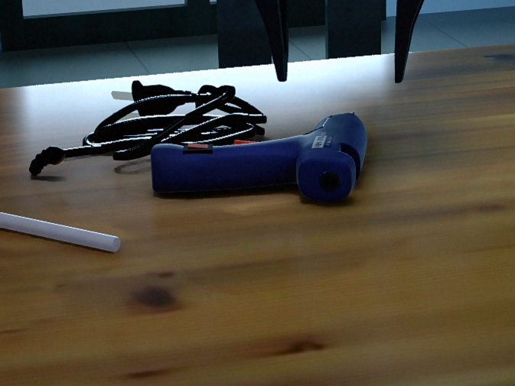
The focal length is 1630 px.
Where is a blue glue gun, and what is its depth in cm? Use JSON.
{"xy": [239, 167], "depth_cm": 82.8}
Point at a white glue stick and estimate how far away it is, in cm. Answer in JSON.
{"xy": [90, 241], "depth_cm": 76.2}
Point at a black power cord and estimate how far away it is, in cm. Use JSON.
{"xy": [138, 128], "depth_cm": 91.4}
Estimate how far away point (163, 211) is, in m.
0.812
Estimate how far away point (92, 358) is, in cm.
64.9
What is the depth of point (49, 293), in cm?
71.4
